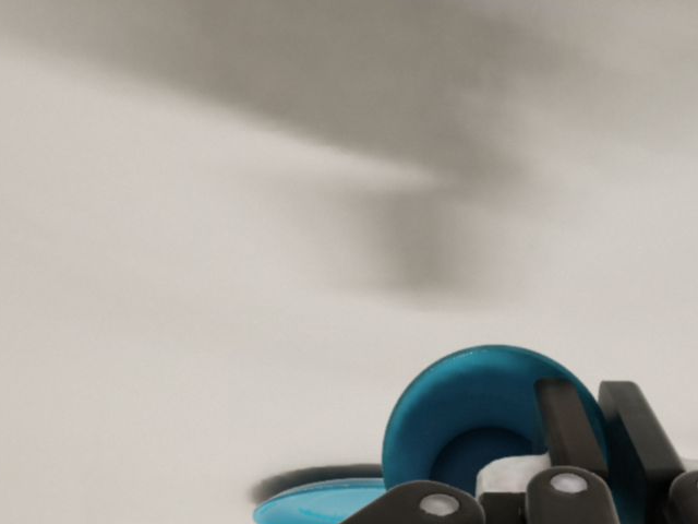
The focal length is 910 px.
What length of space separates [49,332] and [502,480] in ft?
0.521

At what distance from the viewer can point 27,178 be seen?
0.188 meters

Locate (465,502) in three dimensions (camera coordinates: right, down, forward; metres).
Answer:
(0.015, 0.031, 0.118)

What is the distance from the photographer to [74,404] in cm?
30.2

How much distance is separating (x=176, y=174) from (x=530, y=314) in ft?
0.343

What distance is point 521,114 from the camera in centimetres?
16.6

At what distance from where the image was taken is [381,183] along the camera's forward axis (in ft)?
0.615

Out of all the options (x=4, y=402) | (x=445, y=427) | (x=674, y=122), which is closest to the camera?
(x=674, y=122)

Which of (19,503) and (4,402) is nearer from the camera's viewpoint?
(4,402)

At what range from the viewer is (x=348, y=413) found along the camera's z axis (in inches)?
12.14

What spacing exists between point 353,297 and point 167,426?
0.390 ft

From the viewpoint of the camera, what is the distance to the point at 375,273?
0.221 meters

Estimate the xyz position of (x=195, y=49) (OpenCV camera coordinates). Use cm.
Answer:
(-2.5, -3.5, 15.4)

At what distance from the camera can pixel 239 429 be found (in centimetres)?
32.4

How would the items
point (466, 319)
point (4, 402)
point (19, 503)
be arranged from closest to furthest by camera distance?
point (466, 319)
point (4, 402)
point (19, 503)

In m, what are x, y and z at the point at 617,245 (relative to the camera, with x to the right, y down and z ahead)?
(0.063, -0.004, 0.208)

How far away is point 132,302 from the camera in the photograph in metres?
0.237

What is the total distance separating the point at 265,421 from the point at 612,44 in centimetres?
20.4

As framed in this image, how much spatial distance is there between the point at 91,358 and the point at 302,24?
0.502ft

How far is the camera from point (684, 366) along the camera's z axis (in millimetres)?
271

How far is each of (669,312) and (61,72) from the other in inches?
6.42

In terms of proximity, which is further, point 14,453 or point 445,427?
point 14,453

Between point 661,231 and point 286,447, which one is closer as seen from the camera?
point 661,231
